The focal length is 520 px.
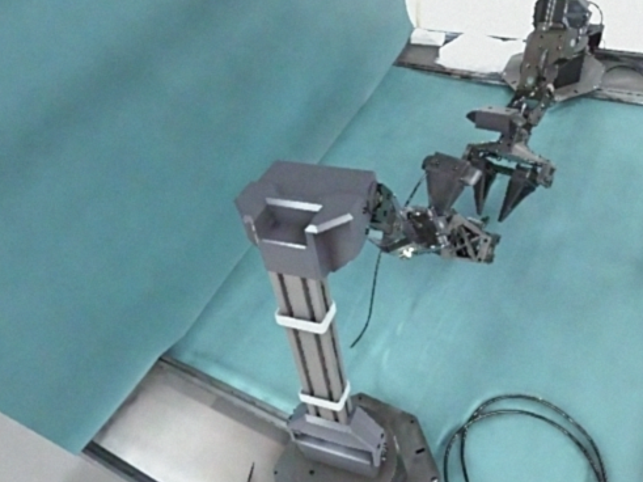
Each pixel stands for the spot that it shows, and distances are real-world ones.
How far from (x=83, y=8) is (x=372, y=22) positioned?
74.5cm

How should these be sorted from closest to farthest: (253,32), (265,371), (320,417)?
(320,417) → (265,371) → (253,32)

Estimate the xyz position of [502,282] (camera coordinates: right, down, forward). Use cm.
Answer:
(29.8, 6.8, 83.6)

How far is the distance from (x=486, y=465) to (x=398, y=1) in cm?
109.4

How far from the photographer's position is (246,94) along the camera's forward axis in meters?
0.918

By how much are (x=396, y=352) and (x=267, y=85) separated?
0.528 m

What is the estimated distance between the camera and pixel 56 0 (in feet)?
1.987

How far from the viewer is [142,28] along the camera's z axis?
2.319 feet

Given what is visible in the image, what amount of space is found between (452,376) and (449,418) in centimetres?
6.3

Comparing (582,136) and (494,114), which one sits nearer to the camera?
(494,114)

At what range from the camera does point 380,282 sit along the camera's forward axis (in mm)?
888

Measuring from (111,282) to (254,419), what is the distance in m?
0.289

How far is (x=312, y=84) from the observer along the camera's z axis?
107.8cm

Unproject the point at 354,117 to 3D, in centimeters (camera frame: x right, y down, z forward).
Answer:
(7.7, -28.5, 120.2)

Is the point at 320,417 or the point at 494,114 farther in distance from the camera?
the point at 494,114

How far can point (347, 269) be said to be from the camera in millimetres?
921

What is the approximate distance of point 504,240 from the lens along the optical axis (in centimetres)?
89.0

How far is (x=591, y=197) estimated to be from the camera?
2.988 feet

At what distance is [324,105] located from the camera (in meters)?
1.133

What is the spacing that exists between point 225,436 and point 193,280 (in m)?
0.275

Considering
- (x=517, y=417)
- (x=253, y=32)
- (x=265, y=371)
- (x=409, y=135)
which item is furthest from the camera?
(x=409, y=135)

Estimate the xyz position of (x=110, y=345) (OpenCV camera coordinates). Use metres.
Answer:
(-0.314, 0.156, 0.802)

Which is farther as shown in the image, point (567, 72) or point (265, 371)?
point (567, 72)
